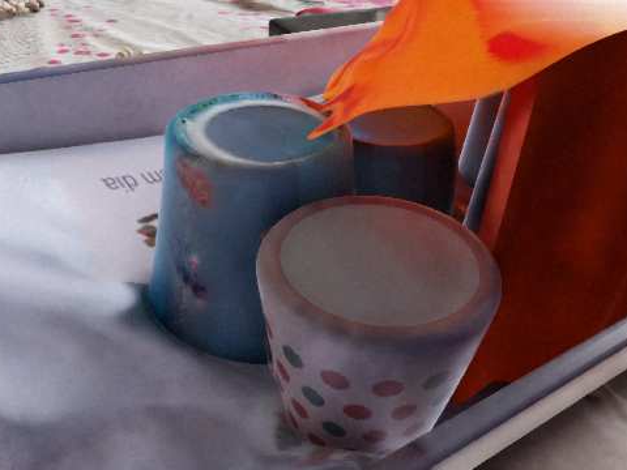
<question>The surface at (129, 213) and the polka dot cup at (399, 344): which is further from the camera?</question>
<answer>surface at (129, 213)</answer>
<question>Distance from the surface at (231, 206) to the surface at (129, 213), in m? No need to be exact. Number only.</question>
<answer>0.12</answer>
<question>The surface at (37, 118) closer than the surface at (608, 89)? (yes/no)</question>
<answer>No</answer>
